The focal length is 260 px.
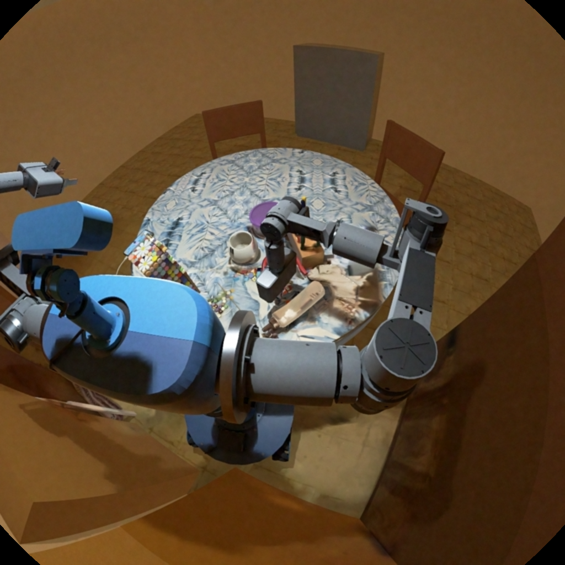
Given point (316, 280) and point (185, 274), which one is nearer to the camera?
point (185, 274)

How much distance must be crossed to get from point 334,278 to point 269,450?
78.5 cm

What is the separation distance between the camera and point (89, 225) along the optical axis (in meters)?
0.173

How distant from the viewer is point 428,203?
39.4cm

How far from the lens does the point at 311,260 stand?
2.825 ft

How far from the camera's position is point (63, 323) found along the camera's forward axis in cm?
28.5

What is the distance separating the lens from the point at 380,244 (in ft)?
1.516

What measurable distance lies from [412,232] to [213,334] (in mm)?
354

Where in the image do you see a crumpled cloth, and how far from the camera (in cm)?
(341, 287), 82.0 cm

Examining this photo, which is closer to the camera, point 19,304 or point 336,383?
point 336,383

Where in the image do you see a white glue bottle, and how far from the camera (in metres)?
[296, 310], 0.755 metres

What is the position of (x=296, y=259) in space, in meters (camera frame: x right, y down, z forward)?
(0.038, -0.064, 0.711)

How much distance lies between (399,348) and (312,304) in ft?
1.687

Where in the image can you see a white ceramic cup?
(245, 253)

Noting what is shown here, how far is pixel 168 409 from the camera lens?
11.17 inches

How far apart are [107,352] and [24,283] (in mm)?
481

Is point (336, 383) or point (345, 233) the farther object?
point (345, 233)

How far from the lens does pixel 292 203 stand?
565 millimetres

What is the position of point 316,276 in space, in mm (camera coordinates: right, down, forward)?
(114, -19, 854)

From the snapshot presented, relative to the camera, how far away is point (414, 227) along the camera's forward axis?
390 mm
